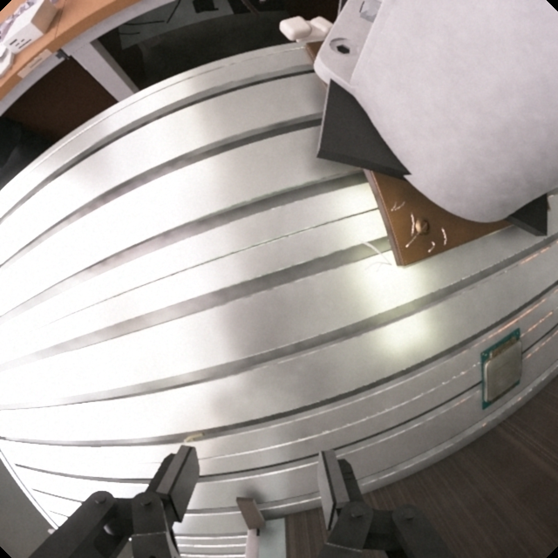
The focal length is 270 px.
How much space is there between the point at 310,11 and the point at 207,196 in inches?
44.81

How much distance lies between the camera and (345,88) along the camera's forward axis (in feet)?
0.360

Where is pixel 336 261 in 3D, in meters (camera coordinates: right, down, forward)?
(0.033, -0.010, 0.151)

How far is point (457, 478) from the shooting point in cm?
12.2

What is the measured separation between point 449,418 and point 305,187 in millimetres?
187

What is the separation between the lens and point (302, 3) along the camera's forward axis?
0.672m

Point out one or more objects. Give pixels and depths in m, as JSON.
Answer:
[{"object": "cpu", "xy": [501, 365], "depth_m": 0.139}]

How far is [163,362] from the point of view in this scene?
0.141 metres

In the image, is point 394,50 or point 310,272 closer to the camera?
point 394,50

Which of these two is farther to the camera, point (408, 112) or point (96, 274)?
point (96, 274)

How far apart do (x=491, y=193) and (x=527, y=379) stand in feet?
0.587

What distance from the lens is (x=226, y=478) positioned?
0.492ft

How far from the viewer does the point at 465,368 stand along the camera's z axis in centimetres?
14.4

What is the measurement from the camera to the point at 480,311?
141 millimetres

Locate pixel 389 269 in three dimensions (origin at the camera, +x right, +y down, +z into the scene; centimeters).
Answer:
(6.1, -0.5, 13.9)

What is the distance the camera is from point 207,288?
0.139 m

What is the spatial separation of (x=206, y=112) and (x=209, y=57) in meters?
1.221
